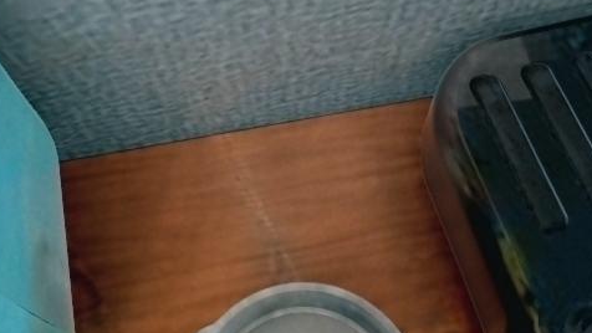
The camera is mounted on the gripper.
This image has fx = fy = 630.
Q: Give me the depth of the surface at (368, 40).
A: About 10.7 inches.
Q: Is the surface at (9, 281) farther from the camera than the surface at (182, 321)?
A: No.
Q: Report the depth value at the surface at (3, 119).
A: About 7.7 inches.
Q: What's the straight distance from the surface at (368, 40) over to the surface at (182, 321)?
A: About 5.6 inches.
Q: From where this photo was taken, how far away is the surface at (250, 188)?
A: About 11.2 inches.
